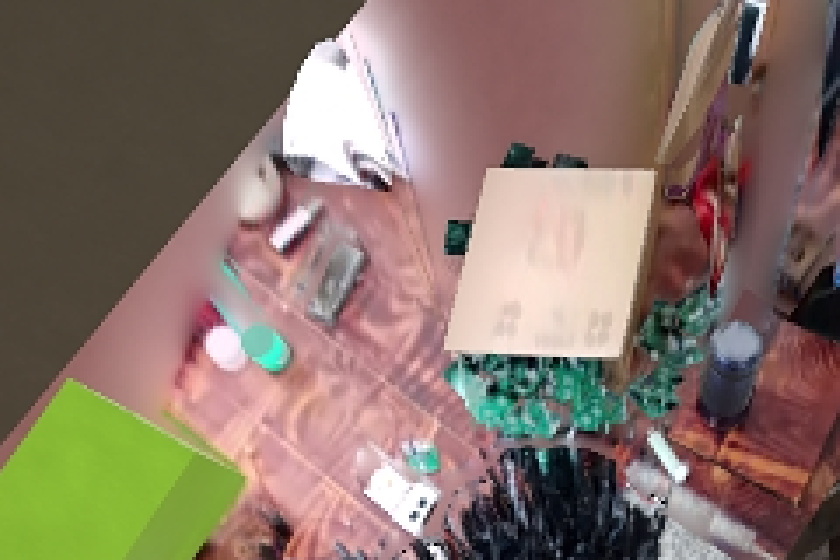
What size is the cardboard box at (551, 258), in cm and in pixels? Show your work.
Actual span ≈ 30.8 cm
Edges: (534, 356), (568, 168)
Span in pixels = sqrt((568 - 534)^2 + (356 - 168)^2) = 191 px
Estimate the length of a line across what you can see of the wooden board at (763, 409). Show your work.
Actual span ≈ 27.0 cm
Edges: (731, 472), (806, 329)
Span in pixels = sqrt((806 - 731)^2 + (472 - 329)^2) = 161 px
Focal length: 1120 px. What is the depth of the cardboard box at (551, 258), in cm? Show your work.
Depth = focal length * actual span / span in pixels = 1120 * 30.8 / 191 = 180.6 cm
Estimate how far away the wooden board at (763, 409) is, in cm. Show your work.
Depth = focal length * actual span / span in pixels = 1120 * 27.0 / 161 = 187.8 cm
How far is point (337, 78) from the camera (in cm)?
215.3
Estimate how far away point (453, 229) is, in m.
2.019
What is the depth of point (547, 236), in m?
1.751
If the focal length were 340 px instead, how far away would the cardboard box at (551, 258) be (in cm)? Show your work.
Depth = focal length * actual span / span in pixels = 340 * 30.8 / 191 = 54.8 cm
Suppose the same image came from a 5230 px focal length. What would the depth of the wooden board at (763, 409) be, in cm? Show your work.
Depth = focal length * actual span / span in pixels = 5230 * 27.0 / 161 = 877.1 cm
